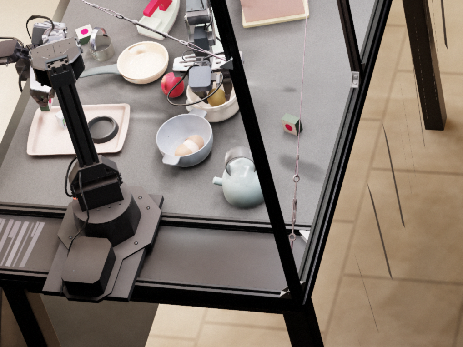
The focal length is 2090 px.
Operator: would the silver metal container seen at [96, 54] be more than 0.03 m across
Robot: Yep.
Operator: How far apart are the grey cookware seen at [193, 122] and the cream toy pan seen at [142, 56] in real space, point to point?
Robot: 0.28 m.
